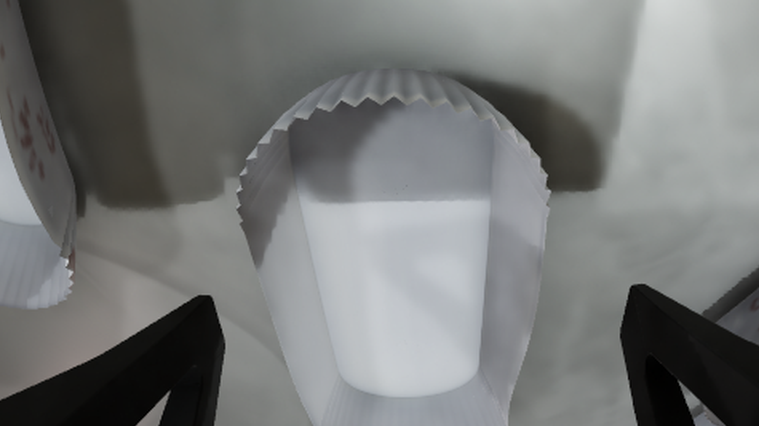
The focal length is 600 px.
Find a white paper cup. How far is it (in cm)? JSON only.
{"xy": [416, 238], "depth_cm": 15.8}
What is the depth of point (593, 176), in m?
0.149
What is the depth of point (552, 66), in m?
0.130
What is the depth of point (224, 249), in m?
0.161
